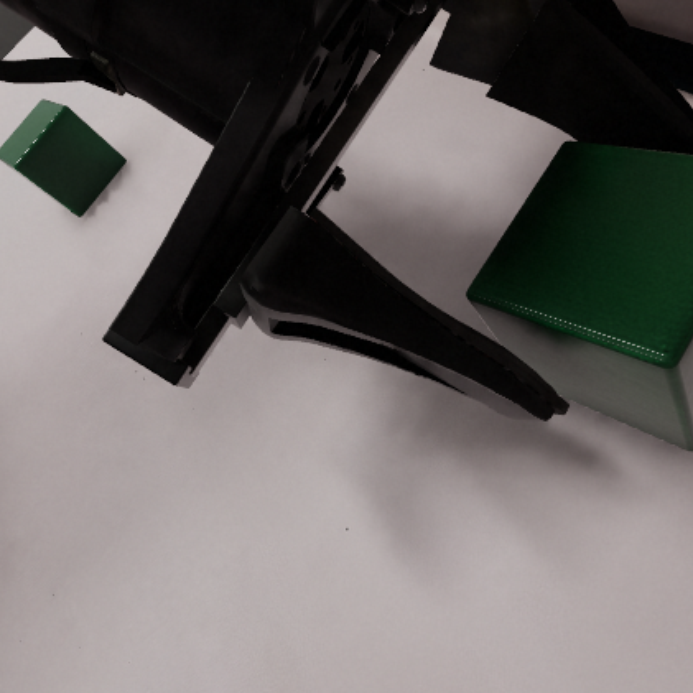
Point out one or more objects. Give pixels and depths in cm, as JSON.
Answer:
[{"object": "green block", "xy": [606, 262], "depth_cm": 12.8}]

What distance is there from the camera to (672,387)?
0.392ft

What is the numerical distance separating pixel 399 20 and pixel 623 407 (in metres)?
0.11

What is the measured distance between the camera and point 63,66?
13.6 cm

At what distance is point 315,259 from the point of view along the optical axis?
11.7 cm

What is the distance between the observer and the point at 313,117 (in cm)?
16.2

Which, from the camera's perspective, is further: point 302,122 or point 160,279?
point 302,122

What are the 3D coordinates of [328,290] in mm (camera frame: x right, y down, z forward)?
(-4, -11, 119)

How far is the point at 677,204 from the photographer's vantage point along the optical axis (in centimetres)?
12.6

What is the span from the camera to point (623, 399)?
0.465 ft

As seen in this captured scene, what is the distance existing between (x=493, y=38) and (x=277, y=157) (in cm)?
7.3

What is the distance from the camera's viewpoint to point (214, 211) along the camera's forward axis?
124 mm

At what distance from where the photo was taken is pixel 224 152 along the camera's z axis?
121 millimetres

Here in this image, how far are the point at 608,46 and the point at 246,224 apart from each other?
0.307ft

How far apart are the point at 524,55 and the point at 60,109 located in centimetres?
30.9

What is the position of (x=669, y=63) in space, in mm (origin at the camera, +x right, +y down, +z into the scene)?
(125, -110, 234)

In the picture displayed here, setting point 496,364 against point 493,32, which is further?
point 493,32
